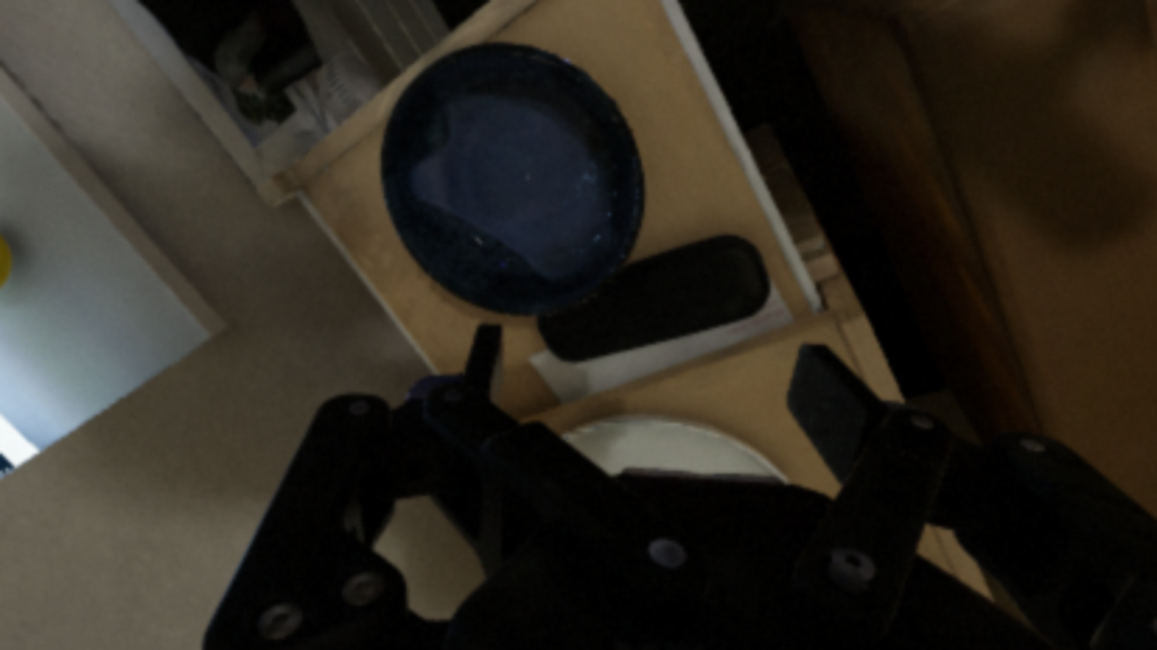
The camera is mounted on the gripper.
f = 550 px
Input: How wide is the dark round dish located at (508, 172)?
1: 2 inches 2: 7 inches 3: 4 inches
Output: 2
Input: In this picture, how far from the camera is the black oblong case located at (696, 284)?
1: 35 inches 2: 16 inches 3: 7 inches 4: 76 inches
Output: 2
